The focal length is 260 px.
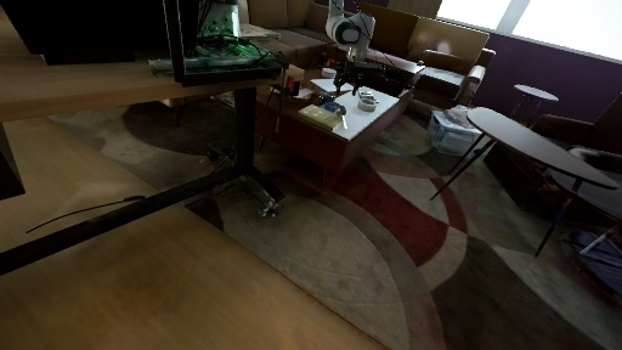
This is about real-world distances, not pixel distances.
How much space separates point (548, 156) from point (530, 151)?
8.4 centimetres

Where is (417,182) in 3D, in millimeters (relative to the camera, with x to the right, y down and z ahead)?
(728, 54, 1796)

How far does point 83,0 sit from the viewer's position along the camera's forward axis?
56.2 centimetres

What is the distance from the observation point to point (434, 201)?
166.5 centimetres

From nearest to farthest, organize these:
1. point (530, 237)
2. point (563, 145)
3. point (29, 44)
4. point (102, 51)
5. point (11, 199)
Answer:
point (29, 44) < point (102, 51) < point (11, 199) < point (530, 237) < point (563, 145)

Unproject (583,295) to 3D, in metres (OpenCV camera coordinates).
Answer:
(1.322, 0.586, 1.271)

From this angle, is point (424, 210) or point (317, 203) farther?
point (424, 210)

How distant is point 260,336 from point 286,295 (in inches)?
6.58

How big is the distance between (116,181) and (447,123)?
2.289 metres

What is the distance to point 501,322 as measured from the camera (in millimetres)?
1084

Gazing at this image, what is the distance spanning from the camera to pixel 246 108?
1.174 metres

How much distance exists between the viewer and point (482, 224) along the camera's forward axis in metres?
1.568

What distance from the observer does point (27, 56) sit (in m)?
0.623

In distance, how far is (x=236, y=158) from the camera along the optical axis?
1393 millimetres

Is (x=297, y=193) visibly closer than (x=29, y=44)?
No

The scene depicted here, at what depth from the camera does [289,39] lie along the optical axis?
2.774 metres

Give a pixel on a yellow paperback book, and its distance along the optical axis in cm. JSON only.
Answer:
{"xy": [329, 120], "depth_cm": 129.6}

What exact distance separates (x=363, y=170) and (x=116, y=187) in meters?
1.427
